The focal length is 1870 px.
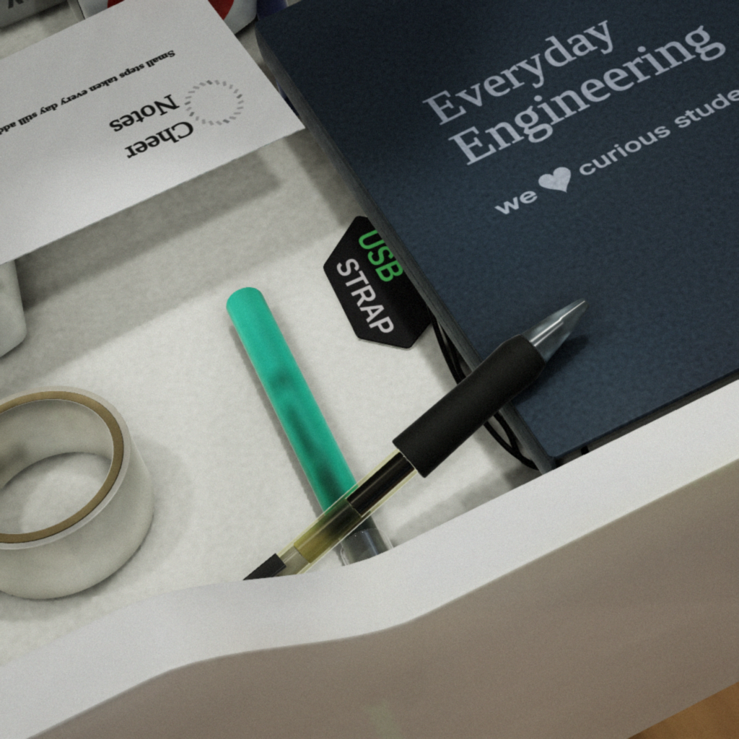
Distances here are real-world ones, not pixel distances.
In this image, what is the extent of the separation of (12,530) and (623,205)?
17.1 centimetres

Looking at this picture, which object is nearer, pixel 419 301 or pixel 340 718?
pixel 340 718

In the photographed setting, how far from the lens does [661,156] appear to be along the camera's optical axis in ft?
1.53

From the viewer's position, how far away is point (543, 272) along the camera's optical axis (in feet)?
1.47

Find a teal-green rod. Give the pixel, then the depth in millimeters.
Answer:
(326, 467), 445 millimeters

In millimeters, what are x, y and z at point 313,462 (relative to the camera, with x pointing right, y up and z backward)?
(-13, -22, -447)

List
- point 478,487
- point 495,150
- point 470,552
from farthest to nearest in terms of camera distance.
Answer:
point 495,150 → point 478,487 → point 470,552

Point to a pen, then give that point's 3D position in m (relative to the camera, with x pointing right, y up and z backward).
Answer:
[483,394], at (0.026, -0.006, -0.421)

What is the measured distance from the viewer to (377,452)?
45.9 centimetres

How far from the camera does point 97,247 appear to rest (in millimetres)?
522

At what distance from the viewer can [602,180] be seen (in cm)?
46.4

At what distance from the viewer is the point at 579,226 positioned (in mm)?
456

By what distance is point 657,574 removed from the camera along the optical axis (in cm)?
36.8

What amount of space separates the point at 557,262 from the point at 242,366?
89 mm

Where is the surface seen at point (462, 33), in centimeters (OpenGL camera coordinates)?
(2.5, 9.1, -50.8)

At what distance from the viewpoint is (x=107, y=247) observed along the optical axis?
521 millimetres

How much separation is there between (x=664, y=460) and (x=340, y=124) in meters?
0.17

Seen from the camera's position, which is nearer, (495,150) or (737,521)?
(737,521)

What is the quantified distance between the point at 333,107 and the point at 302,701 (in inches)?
7.97
